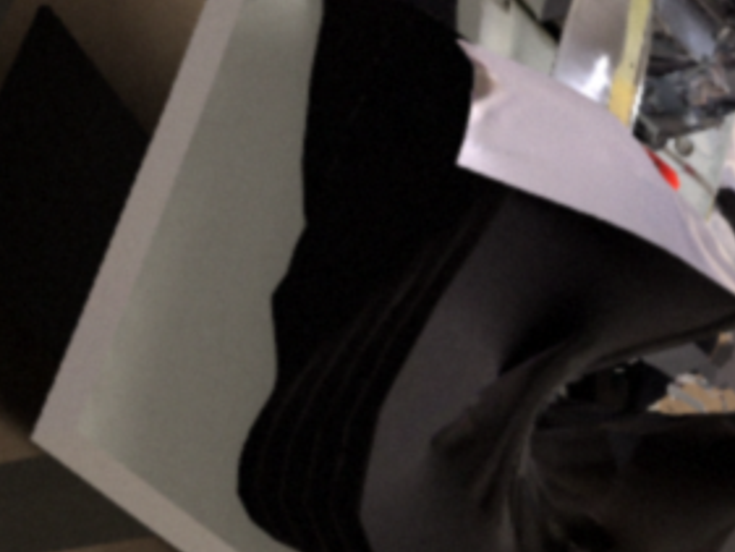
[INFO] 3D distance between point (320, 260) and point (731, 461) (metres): 0.33
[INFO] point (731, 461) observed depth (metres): 1.73
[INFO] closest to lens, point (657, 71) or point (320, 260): point (320, 260)
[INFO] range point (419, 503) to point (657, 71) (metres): 0.58
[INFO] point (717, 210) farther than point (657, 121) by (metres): 0.51
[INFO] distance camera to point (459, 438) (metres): 1.57
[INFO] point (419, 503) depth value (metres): 1.55
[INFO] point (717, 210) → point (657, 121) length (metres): 0.53
